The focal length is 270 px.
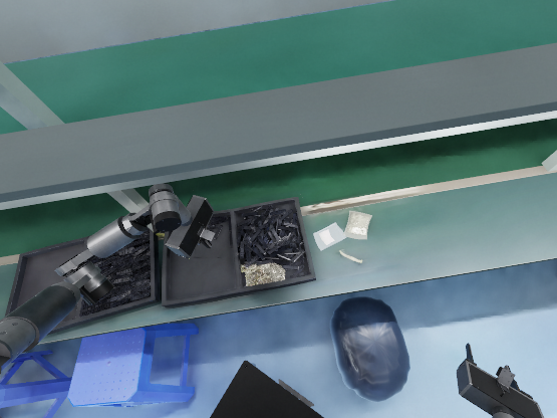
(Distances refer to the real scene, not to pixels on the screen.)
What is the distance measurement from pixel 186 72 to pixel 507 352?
73.71 inches

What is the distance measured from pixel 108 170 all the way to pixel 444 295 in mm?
1728

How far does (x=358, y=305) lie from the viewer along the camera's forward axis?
1292 mm

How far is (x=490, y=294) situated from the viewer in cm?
147.7

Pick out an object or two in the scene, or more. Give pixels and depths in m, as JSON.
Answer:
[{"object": "translucent plastic bag", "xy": [364, 355], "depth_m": 1.161}, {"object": "white bag", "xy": [333, 230], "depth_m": 0.939}, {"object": "blue stool", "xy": [104, 356], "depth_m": 1.119}]

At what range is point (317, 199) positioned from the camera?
1.013 m

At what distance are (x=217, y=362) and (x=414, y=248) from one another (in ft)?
3.941

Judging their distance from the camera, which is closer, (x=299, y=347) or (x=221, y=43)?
(x=221, y=43)

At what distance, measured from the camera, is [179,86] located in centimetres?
64.1

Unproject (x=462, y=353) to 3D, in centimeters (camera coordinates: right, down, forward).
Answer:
(95.2, 74.5, 135.7)

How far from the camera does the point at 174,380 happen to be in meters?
1.450

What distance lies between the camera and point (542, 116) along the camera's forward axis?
451 mm

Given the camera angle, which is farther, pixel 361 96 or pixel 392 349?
pixel 392 349

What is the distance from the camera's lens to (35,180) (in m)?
0.314

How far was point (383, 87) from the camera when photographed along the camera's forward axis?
1.082 ft

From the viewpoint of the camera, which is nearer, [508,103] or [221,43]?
[508,103]

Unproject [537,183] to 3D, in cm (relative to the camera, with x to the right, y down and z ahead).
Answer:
(93.1, -9.2, 94.6)

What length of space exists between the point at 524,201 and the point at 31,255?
5.735 feet
